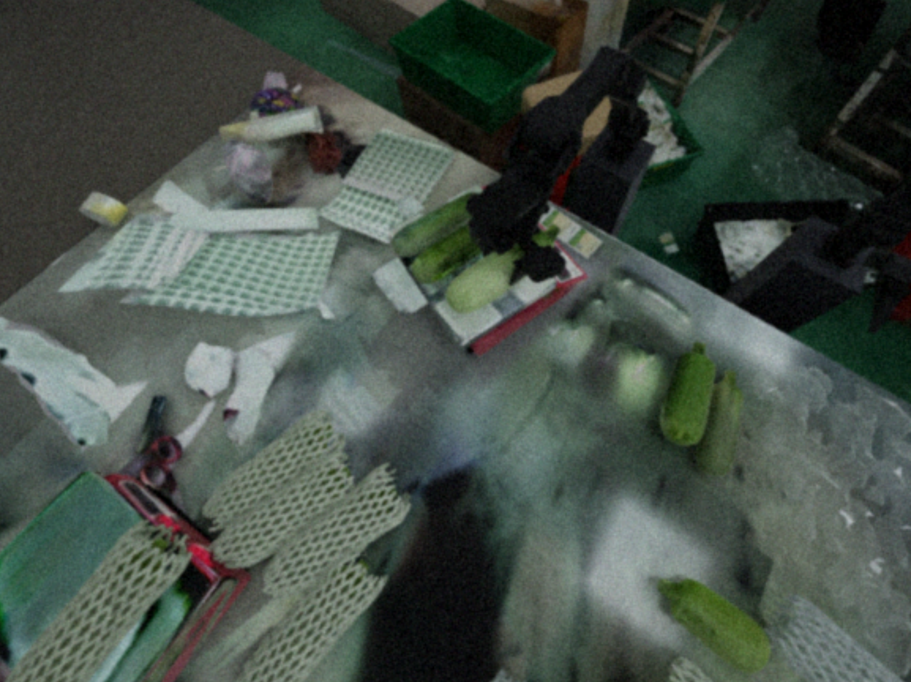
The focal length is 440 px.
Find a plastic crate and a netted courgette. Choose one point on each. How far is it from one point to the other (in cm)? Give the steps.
Plastic crate: pixel (464, 44), depth ~ 199.7 cm
Netted courgette: pixel (321, 550), depth ~ 66.4 cm
Difference across the image ~ 148.0 cm
Depth difference = 199.7 - 66.4 = 133.3 cm
Total distance = sqrt(difference across the image**2 + depth difference**2) = sqrt(148.0**2 + 133.3**2) = 199.2 cm
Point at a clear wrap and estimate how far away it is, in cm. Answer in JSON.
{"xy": [869, 554], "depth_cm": 69.6}
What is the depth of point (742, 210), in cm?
175.8
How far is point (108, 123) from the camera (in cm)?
117.1
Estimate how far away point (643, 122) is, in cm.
95.0
